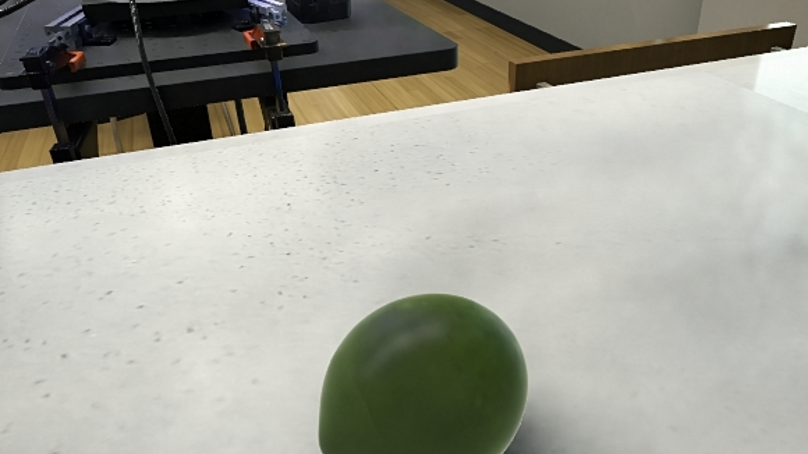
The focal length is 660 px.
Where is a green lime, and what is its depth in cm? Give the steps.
Location: (431, 389)
Endpoints: (335, 350), (512, 439)
Span in pixels = sqrt((512 - 335)**2 + (439 - 350)**2) = 198 px
Actual span ~ 5.8 cm
Depth = focal length * actual span / span in pixels = 660 * 5.8 / 198 = 19.3 cm
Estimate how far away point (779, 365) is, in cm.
25.5
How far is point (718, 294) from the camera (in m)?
0.29
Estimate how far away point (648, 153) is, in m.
0.43
